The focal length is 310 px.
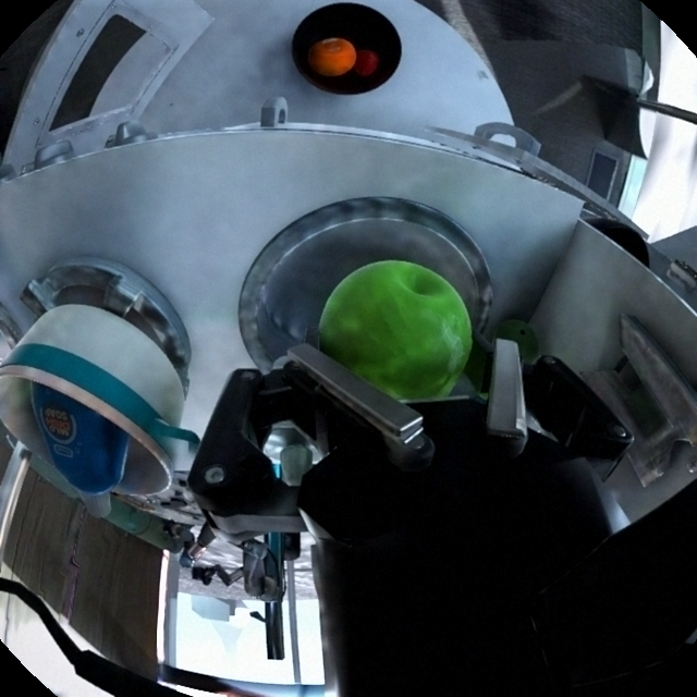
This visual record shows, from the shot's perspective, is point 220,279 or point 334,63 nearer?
point 220,279

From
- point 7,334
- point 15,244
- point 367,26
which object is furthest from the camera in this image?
point 367,26

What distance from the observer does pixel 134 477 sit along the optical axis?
169 mm

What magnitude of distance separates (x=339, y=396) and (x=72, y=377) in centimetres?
11.3

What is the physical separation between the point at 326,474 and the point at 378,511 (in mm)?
17

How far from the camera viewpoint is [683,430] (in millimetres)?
74

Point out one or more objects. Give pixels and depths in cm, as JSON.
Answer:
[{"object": "orange fruit", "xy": [338, 53], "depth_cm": 31.8}, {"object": "red toy fruit", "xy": [364, 64], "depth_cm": 35.1}]

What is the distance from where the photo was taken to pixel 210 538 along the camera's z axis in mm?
1092

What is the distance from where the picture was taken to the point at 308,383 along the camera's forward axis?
104 mm

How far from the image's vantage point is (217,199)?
0.13 metres

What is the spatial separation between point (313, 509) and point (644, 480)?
0.493ft

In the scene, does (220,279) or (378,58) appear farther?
(378,58)

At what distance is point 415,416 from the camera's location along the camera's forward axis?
0.07 metres

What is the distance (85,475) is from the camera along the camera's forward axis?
0.13 m

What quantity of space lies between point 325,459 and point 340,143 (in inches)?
5.11

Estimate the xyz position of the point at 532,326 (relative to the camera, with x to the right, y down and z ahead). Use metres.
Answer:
(0.139, -0.017, 0.208)

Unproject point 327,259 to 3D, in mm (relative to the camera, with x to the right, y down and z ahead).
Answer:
(-16, -66, 226)

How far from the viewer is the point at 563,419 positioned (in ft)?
0.34
